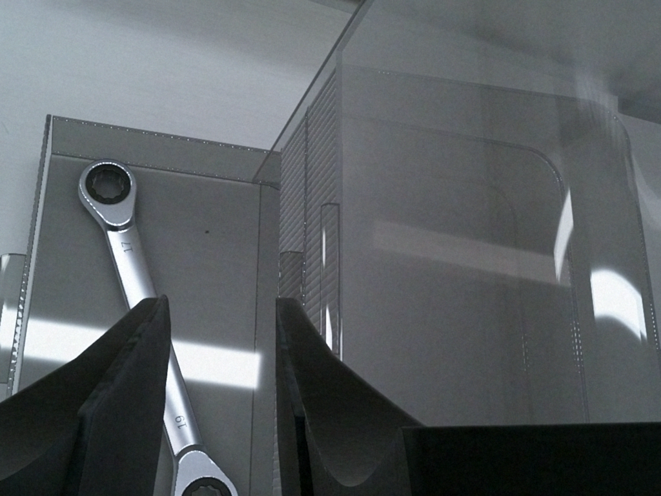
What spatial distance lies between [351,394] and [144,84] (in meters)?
0.48

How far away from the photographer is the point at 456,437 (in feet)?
0.11

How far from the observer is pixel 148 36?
1.813ft

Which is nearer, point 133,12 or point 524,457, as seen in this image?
point 524,457

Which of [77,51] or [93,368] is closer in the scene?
[93,368]

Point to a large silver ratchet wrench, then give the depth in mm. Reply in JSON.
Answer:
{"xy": [136, 278], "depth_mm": 473}

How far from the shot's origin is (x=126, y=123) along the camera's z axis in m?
0.53

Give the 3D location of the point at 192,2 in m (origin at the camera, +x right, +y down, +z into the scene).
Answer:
(-0.102, -0.180, 0.574)

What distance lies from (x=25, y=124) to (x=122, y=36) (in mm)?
96

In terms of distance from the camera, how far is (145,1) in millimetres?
561

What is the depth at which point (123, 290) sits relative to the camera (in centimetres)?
46.9

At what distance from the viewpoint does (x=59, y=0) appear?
538mm

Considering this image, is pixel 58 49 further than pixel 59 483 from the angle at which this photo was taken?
Yes

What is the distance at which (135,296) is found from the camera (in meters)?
0.47

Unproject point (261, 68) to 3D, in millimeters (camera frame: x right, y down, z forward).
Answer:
(-51, -132, 576)

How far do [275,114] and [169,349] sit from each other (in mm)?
436

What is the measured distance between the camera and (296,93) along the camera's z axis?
1.899ft

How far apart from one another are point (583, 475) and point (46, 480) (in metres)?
0.06
